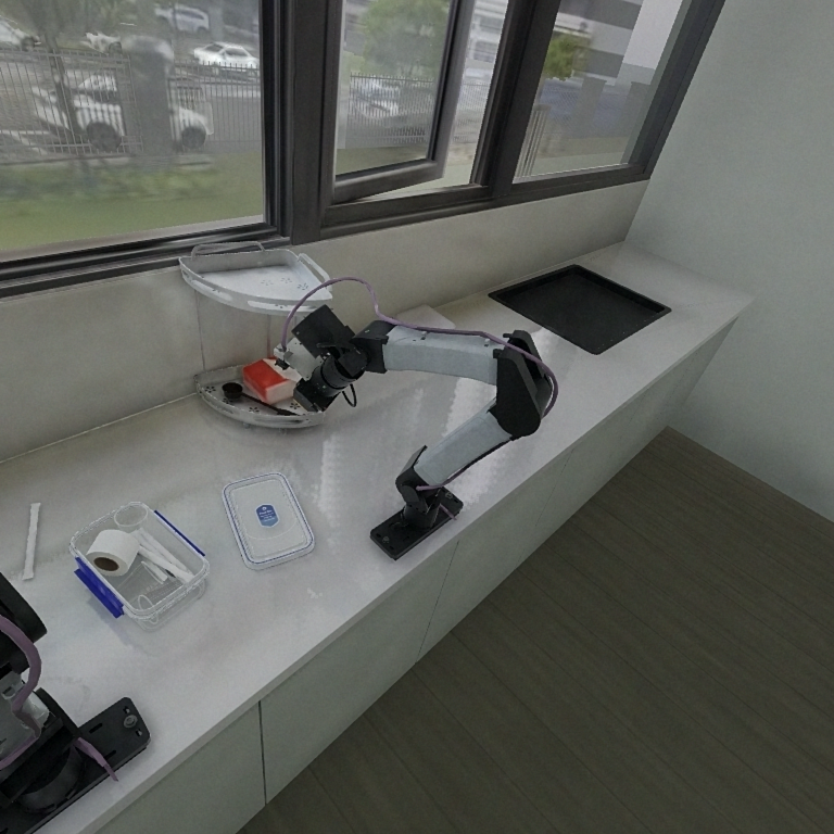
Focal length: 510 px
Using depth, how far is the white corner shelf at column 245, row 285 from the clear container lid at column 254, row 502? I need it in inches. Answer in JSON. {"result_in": 16.7}
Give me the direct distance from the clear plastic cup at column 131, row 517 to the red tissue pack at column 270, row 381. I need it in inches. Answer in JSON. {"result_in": 16.5}
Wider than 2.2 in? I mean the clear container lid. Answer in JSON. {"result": true}
